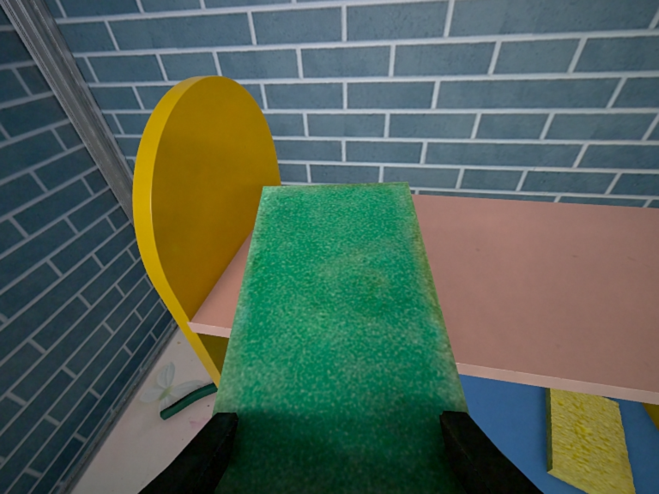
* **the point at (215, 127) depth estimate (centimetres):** 20.7
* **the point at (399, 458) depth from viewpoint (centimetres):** 7.1
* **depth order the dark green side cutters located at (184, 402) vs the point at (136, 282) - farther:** point at (136, 282)
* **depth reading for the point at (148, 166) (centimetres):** 15.5
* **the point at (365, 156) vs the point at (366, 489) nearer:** point at (366, 489)
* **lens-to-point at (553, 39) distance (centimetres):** 33.6
